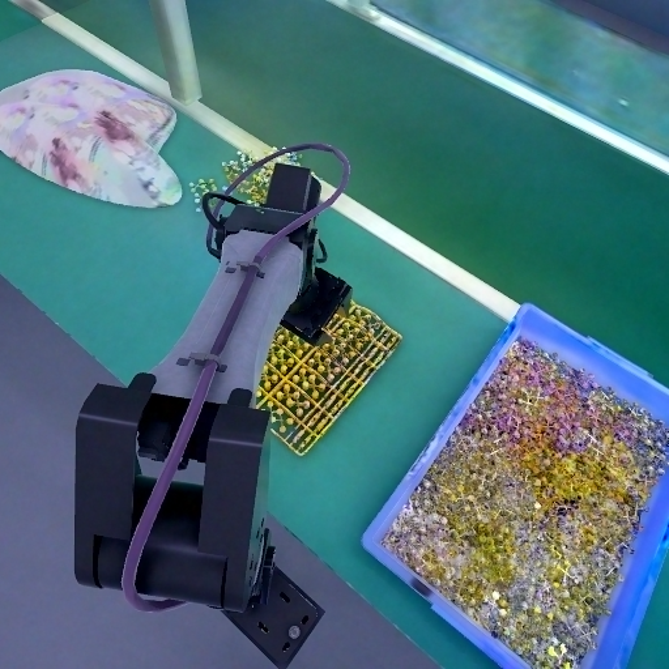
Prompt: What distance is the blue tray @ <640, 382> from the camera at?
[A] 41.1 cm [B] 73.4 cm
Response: [B]

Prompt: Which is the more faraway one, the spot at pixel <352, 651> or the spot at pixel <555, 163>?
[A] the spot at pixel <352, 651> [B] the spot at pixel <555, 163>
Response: [A]

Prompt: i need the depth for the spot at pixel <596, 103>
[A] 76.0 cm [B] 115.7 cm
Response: [B]

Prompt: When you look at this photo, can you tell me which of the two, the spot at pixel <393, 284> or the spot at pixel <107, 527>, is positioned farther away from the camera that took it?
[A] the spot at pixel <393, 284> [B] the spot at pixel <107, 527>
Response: [A]

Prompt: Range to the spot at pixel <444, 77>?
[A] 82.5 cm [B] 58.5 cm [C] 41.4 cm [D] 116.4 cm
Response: [D]

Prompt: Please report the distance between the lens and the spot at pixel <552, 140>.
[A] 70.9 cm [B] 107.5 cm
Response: [B]

